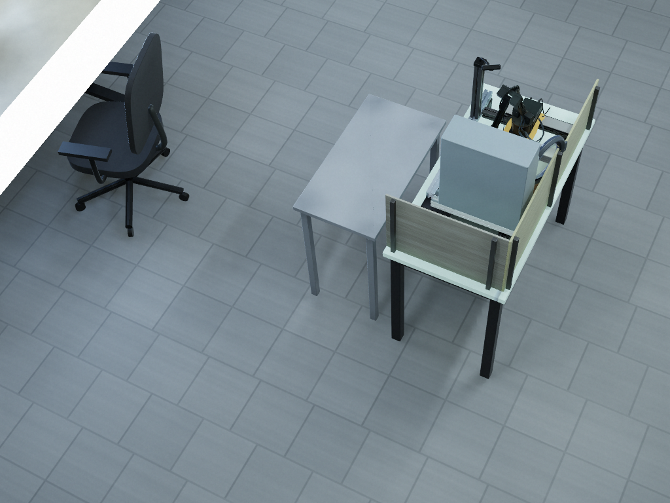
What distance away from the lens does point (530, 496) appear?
14.988 feet

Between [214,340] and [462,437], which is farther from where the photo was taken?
[214,340]

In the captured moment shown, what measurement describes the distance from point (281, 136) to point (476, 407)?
6.713ft

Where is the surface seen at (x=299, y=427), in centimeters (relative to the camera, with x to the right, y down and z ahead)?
(-16.9, 84.9, 482.7)

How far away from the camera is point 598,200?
216.77 inches

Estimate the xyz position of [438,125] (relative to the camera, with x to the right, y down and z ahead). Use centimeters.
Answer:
(50.5, -61.3, 486.0)

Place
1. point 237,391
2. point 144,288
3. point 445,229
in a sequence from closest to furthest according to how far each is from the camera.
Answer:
point 445,229 < point 237,391 < point 144,288

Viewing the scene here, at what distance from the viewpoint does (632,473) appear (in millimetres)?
4603

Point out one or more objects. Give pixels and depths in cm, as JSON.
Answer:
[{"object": "washing machine", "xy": [470, 158], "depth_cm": 407.4}]

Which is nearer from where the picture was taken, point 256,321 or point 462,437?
point 462,437

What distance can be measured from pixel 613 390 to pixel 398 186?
145.1 centimetres

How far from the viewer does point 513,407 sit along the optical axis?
15.829ft

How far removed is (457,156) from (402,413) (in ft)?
4.591

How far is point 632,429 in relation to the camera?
472.8cm

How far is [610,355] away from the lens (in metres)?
4.956

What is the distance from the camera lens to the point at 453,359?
499.1 centimetres

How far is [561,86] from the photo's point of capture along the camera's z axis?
6010 mm

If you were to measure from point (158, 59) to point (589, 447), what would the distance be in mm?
2831
